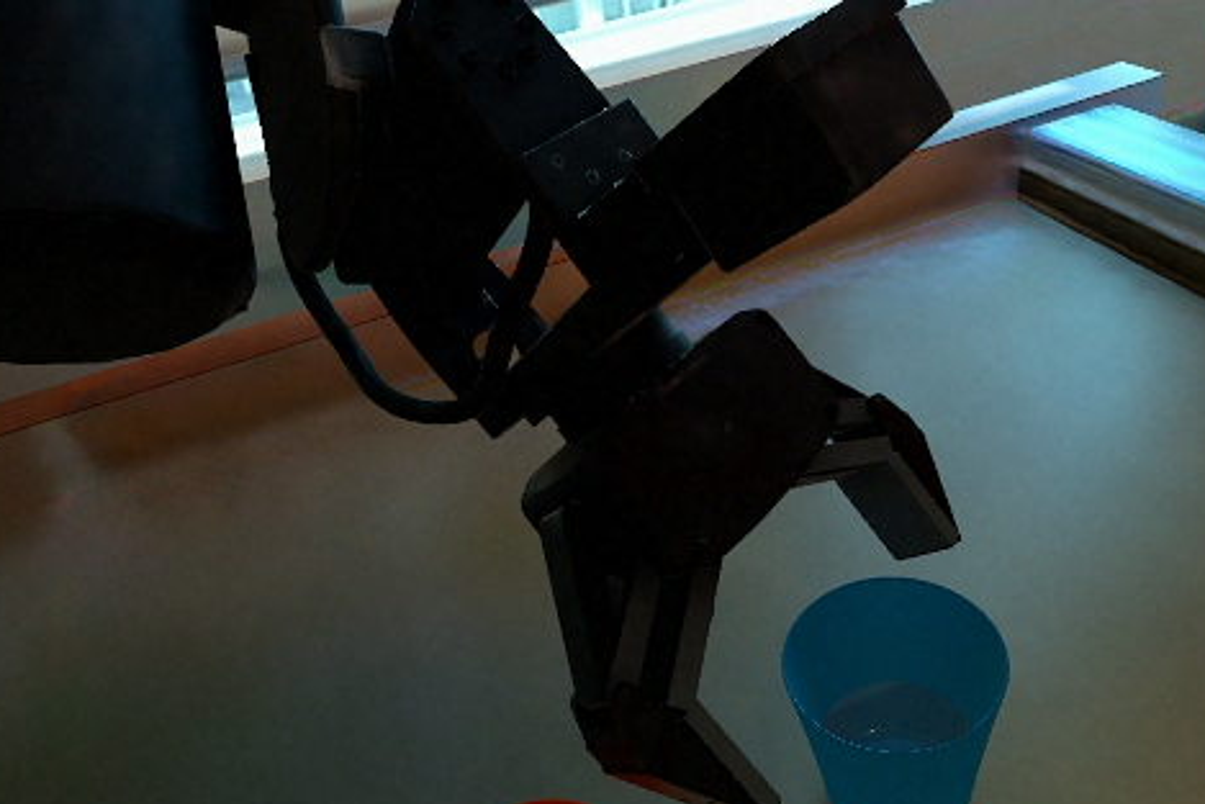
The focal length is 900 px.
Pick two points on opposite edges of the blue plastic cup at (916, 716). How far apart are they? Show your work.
True size ≈ 7.5 cm
Opposite edges: (783, 673), (988, 740)
Size in pixels = sqrt((988 - 783)^2 + (740 - 673)^2) = 216 px
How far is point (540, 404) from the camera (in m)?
0.249
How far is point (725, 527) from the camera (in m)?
0.236
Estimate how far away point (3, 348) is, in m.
0.205
